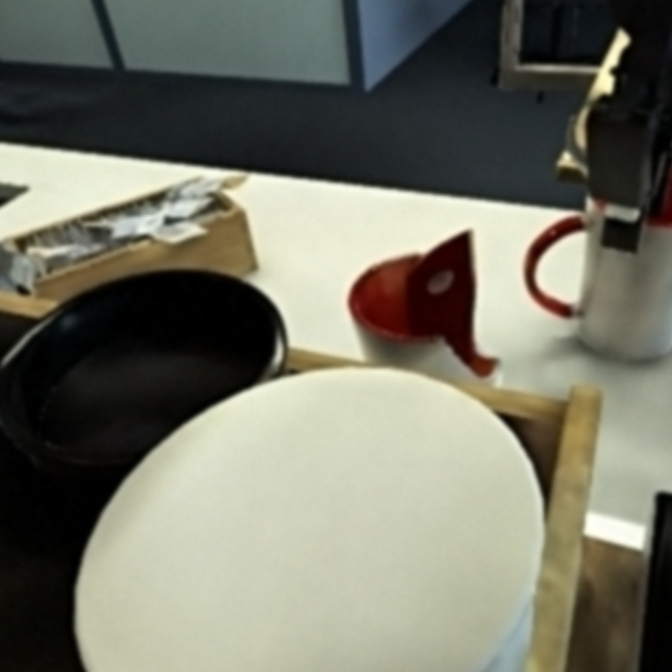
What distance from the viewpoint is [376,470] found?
0.093m

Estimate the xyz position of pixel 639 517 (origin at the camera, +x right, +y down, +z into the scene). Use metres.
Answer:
(0.174, 0.104, 0.337)

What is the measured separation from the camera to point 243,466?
0.099m

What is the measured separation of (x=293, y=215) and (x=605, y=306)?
346mm

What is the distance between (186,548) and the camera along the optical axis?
0.289 ft

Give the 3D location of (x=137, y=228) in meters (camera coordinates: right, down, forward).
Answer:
(-0.151, -0.082, 0.533)

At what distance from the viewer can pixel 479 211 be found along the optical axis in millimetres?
633

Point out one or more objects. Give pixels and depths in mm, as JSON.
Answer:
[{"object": "white container", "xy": [277, 658], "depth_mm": 73}]

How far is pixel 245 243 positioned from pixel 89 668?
506mm

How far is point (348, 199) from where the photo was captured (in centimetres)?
68.4

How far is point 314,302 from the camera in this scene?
1.776 feet

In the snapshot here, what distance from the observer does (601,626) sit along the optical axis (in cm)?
16.3

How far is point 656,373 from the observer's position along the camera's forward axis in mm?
425
